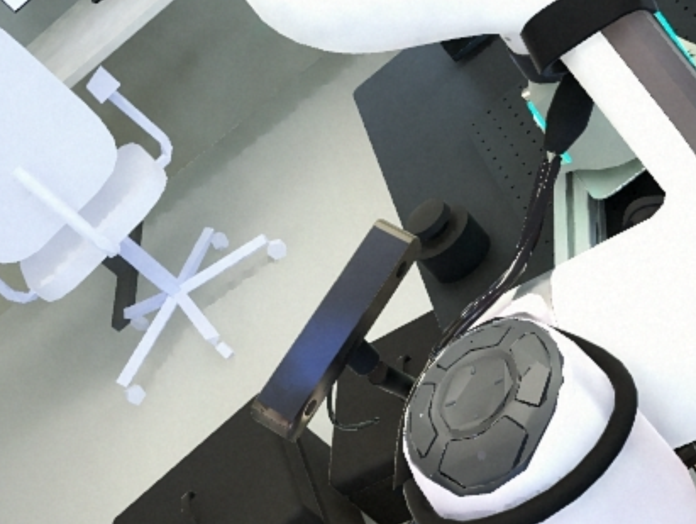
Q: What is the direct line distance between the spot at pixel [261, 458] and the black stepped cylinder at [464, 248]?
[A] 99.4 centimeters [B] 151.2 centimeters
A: A
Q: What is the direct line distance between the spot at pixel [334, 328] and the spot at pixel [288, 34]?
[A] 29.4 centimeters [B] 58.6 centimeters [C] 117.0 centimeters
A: A
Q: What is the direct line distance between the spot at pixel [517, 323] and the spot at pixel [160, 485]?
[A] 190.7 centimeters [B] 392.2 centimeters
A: A
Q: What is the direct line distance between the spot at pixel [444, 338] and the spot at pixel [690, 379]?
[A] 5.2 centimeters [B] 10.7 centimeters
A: B
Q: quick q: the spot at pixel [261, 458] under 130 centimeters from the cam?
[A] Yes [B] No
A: B
